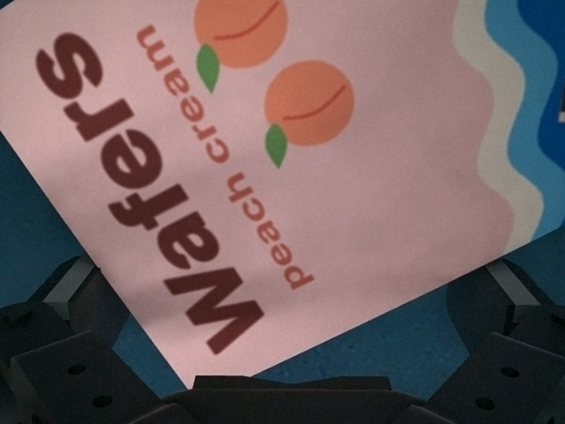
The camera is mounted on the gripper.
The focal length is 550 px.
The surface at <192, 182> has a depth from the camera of 12cm.
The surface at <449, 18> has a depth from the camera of 11cm.
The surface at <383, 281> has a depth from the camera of 13cm.
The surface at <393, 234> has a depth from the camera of 12cm.
